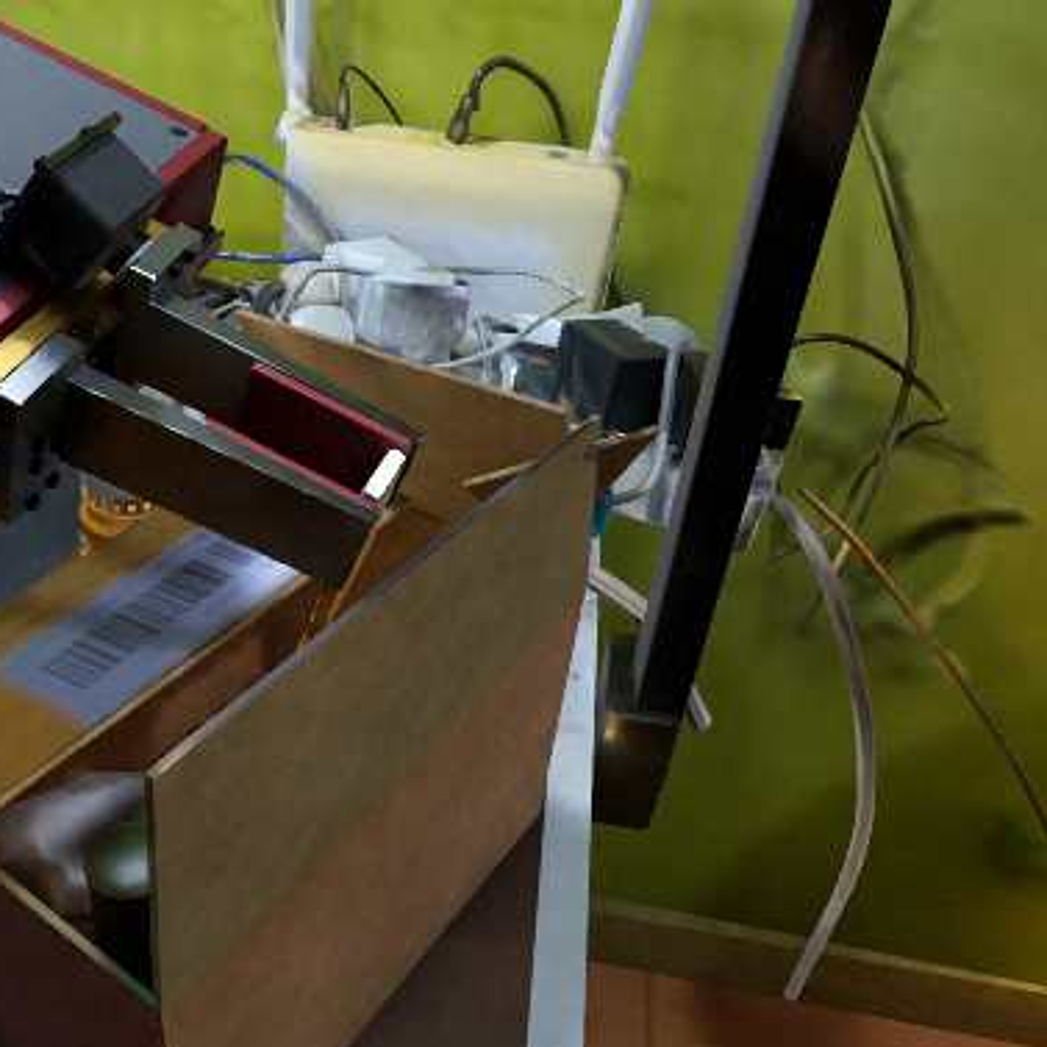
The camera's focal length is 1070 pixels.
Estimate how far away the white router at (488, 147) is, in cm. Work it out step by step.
True size ≈ 20.6 cm
Edges: (278, 126), (624, 161)
Size in pixels = √((624 - 278)² + (161 - 126)²) = 348 px
Distance from the camera = focal length · true size / size in pixels = 1070 · 20.6 / 348 = 63.3 cm
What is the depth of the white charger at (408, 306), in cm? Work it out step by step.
True size ≈ 5.9 cm
Edges: (355, 306), (469, 306)
Size in pixels = 469 - 355 = 114 px
Distance from the camera = focal length · true size / size in pixels = 1070 · 5.9 / 114 = 55.4 cm
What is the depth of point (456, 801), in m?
0.317
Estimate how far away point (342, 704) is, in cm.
22.6
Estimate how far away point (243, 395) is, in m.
0.259
